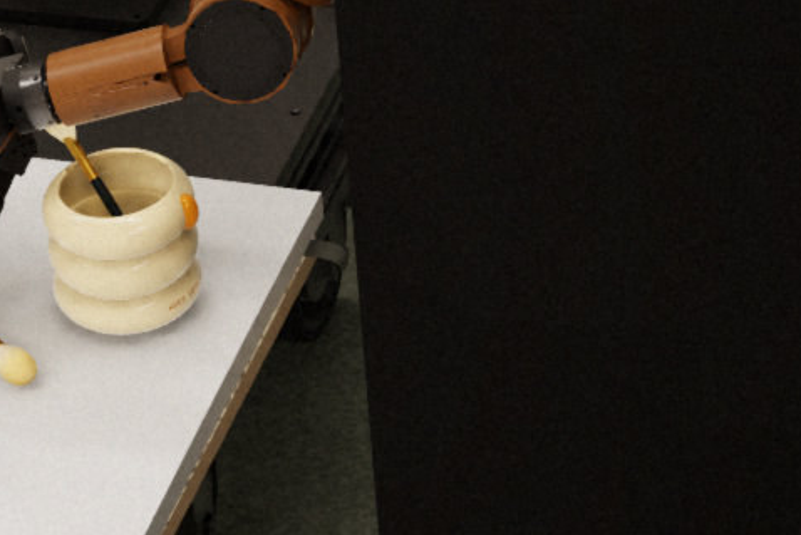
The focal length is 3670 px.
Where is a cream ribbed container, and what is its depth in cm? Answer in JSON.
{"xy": [99, 270], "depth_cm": 251.2}
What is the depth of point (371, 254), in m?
1.06
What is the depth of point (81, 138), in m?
3.16
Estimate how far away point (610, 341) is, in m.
1.05
